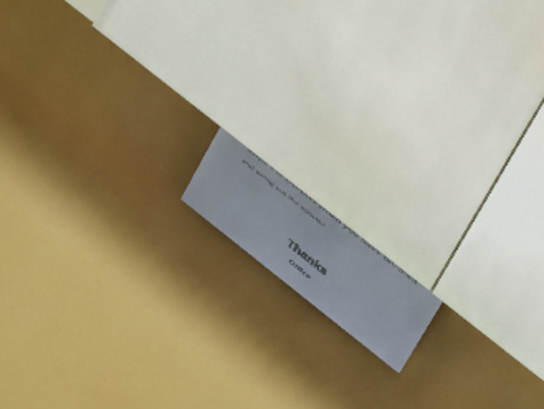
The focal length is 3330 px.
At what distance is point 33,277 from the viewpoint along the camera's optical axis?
3433 millimetres

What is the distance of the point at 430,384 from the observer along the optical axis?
3.20m

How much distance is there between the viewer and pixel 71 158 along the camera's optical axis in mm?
3404

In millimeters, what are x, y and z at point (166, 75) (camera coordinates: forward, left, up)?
(2961, 94, 115)

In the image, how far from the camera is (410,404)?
3215mm

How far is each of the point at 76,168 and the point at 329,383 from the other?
36.1 cm

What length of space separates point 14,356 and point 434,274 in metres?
0.74

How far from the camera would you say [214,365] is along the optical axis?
332.7 centimetres

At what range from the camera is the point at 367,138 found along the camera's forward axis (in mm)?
2860

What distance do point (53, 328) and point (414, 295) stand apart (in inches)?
16.64

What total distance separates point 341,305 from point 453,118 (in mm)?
472

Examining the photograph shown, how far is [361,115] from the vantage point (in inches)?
112.69

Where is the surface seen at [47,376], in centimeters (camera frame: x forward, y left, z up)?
(343.0, 23.1, -17.7)

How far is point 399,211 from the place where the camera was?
112.10 inches

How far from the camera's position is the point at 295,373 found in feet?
10.76

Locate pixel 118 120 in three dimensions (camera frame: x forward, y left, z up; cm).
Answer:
(337.3, 15.6, 8.5)
